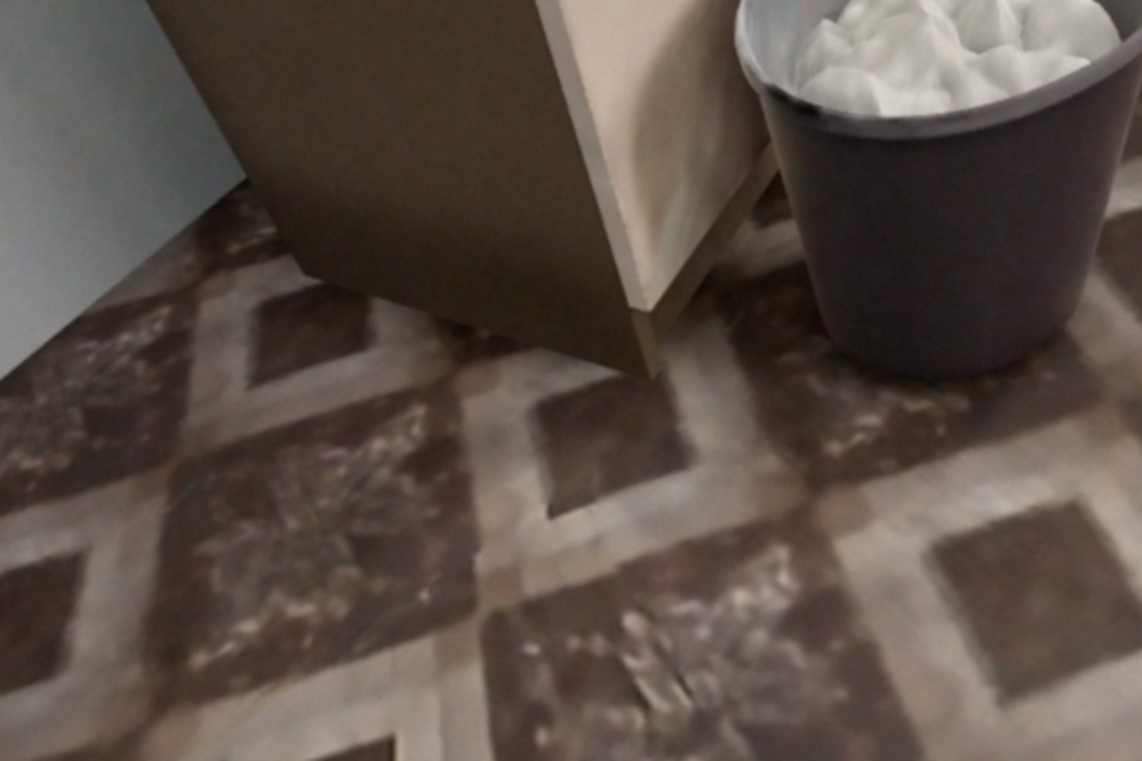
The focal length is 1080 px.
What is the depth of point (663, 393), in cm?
70.6
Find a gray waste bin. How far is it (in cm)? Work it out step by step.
Position in the image: (905, 75)
Endpoints: (742, 66), (1114, 182)
Apparent size = √((1114 - 742)² + (182 - 66)²) = 390 px
True size ≈ 22.0 cm
Distance = focal length × true size / apparent size = 1080 × 22.0 / 390 = 60.9 cm
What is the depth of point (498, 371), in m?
0.75
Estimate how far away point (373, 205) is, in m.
0.73
